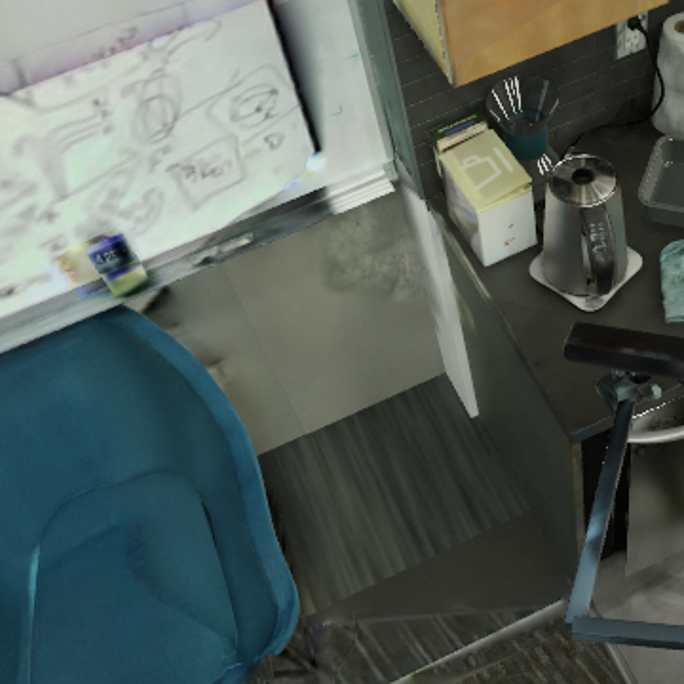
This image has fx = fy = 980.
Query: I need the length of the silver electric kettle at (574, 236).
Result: 25 centimeters
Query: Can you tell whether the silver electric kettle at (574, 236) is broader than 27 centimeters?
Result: no
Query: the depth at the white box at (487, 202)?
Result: 172 centimeters
